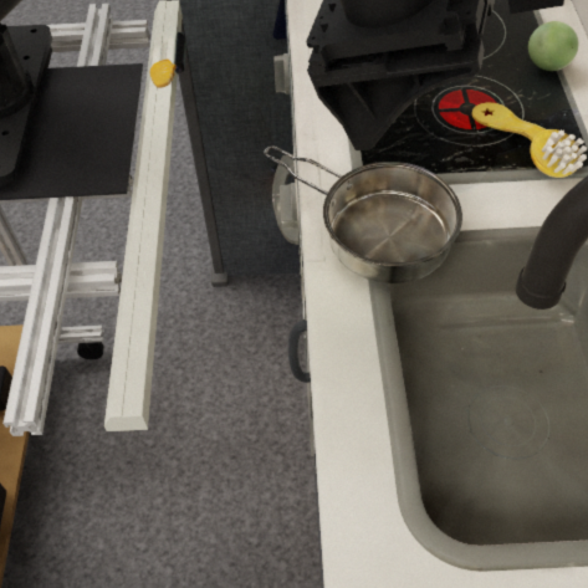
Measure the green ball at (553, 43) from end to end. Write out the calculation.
Actual span: about 4.0 cm
Endpoints: (553, 21), (553, 70)
Span in the image = 70 - 21 = 49 px
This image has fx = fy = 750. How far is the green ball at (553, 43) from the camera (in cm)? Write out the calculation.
Distance from the camera = focal length * actual span / span in the image = 750 * 4.0 / 49 = 61.2 cm
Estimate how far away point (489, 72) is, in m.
0.67
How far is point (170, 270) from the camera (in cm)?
136.6
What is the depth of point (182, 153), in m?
1.55
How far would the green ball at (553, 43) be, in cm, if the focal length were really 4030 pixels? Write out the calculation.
Distance from the camera = focal length * actual span / span in the image = 4030 * 4.0 / 49 = 329.0 cm
